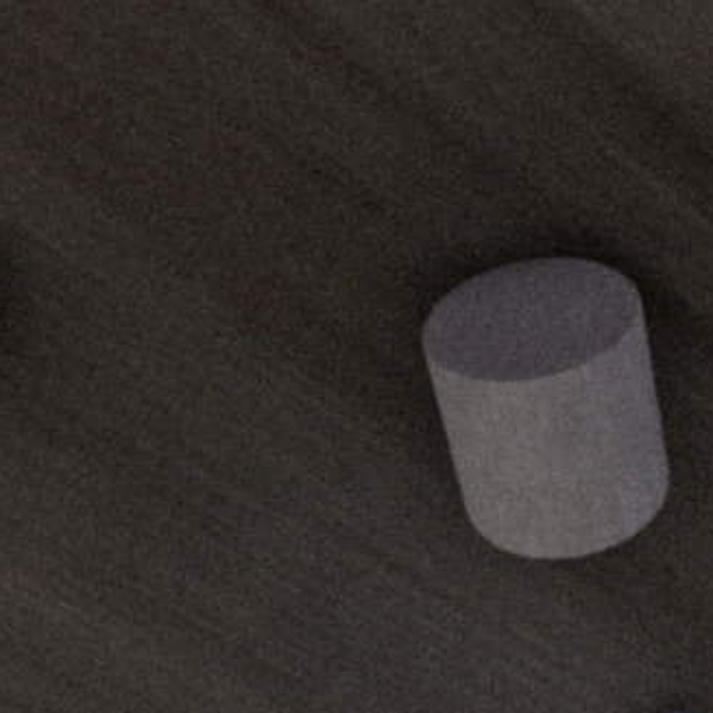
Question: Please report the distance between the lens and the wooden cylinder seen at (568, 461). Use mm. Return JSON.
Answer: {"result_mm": 164}

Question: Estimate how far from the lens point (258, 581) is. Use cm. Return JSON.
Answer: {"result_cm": 21.7}

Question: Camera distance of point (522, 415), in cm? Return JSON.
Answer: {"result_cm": 16.0}

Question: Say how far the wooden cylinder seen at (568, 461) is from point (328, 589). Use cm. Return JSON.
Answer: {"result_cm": 6.7}

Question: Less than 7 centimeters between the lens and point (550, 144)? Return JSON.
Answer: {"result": false}

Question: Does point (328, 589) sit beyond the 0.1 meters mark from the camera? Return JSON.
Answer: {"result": true}

